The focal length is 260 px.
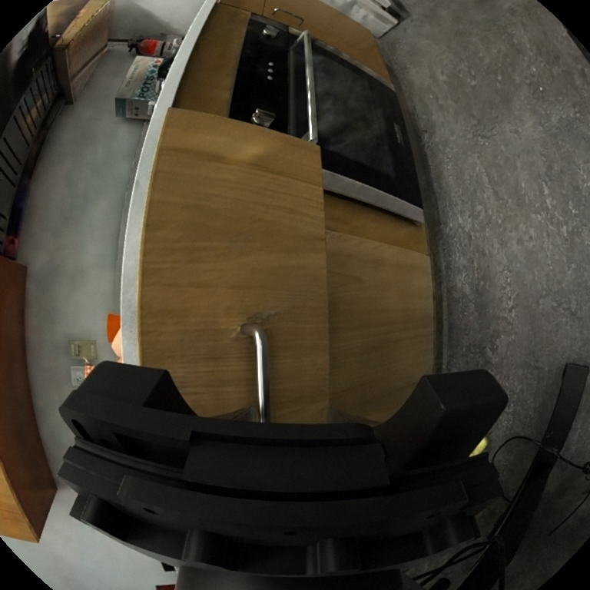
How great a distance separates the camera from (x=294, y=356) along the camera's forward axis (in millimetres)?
201

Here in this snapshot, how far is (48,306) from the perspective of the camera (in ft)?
2.15

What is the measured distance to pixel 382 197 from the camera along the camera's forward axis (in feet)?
1.93

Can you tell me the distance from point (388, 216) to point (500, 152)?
1.552 ft

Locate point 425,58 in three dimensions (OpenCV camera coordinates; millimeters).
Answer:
(569, -1025, 708)

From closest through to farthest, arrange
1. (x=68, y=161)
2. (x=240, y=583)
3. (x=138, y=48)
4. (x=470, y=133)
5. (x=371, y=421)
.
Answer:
(x=240, y=583) → (x=371, y=421) → (x=470, y=133) → (x=68, y=161) → (x=138, y=48)

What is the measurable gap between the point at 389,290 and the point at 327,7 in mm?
1297

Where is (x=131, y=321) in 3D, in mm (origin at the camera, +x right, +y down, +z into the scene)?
(-224, 36, 311)

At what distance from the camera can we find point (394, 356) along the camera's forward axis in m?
0.60

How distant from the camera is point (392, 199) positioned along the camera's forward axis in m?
0.61

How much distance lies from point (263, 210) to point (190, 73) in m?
0.48

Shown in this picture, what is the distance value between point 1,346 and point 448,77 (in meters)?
1.81

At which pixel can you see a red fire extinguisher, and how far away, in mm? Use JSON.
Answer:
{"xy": [155, 46], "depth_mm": 753}

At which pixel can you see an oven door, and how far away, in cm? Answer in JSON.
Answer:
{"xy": [329, 87], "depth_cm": 53.7}

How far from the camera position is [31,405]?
21.96 inches

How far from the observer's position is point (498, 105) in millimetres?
515

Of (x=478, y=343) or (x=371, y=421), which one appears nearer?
(x=371, y=421)

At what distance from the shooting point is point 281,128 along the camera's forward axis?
450mm

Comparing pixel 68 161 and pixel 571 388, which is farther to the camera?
pixel 68 161
